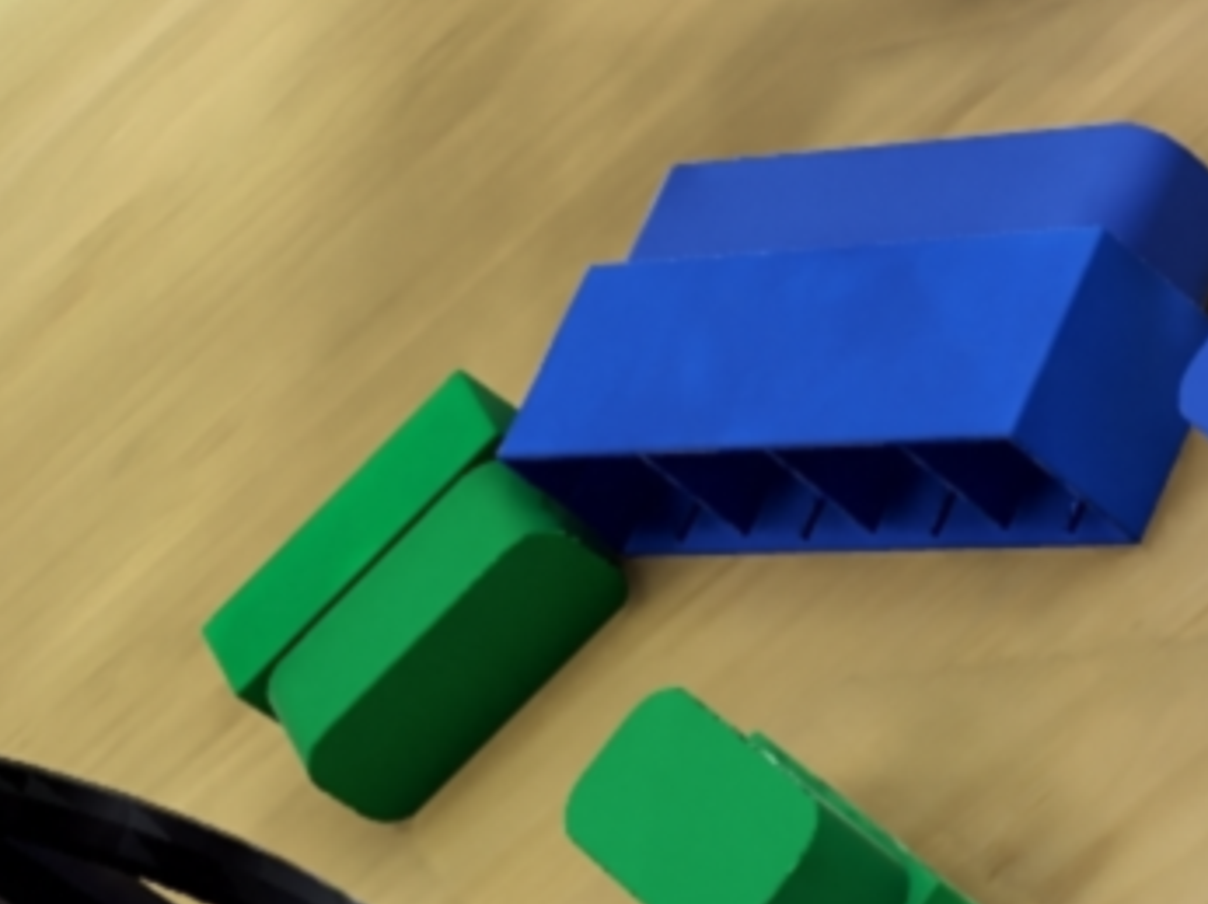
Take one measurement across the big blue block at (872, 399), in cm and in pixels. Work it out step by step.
Physical size ≈ 6.5 cm
Edge pixels: (866, 146), (876, 550)
Size in pixels = √((876 - 866)² + (550 - 146)²) = 404 px
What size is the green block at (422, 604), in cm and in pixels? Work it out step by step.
Physical size ≈ 5.8 cm
Edge pixels: (290, 737), (539, 488)
Size in pixels = √((539 - 290)² + (737 - 488)²) = 352 px
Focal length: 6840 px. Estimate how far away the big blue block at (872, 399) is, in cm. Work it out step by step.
Distance from the camera = focal length · physical size / size in pixels = 6840 · 6.5 / 404 = 110.0 cm
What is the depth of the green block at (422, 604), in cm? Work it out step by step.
Distance from the camera = focal length · physical size / size in pixels = 6840 · 5.8 / 352 = 112.7 cm
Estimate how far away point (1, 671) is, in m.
1.25
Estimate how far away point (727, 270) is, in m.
1.10
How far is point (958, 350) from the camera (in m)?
1.04
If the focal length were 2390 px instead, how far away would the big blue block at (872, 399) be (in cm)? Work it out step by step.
Distance from the camera = focal length · physical size / size in pixels = 2390 · 6.5 / 404 = 38.5 cm
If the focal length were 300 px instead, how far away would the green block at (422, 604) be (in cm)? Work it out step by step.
Distance from the camera = focal length · physical size / size in pixels = 300 · 5.8 / 352 = 4.9 cm
